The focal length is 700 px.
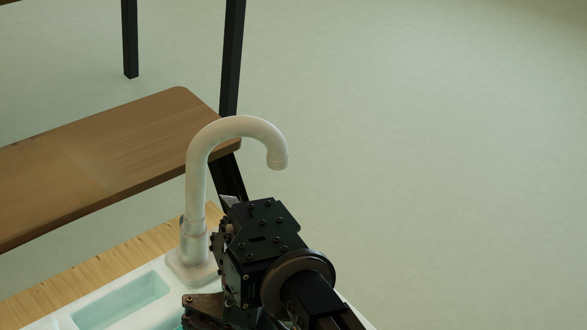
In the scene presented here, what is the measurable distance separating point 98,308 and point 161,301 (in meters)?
0.062

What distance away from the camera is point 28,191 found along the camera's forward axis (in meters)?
0.750

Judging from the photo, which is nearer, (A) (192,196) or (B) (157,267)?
(A) (192,196)

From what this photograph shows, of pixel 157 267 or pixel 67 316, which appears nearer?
pixel 67 316

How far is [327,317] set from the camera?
39.2 cm

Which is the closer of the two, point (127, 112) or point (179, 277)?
point (179, 277)

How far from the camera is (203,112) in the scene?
2.943 feet

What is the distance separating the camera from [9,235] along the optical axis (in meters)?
0.699

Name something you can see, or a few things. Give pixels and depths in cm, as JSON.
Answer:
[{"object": "faucet spout", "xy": [223, 129], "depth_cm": 60.6}]

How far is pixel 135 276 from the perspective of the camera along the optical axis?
69.5 centimetres

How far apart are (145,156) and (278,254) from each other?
1.390 ft

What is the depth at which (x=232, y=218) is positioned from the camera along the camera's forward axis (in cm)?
48.4

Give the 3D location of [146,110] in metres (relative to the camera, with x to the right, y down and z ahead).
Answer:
(-0.187, -0.070, 0.886)

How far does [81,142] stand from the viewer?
0.823m

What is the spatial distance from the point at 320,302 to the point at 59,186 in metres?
0.457

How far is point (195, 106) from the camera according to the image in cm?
90.4

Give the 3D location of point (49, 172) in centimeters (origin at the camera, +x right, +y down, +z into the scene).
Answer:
(-27.3, 0.9, 77.7)

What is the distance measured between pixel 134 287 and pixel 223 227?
9.70 inches
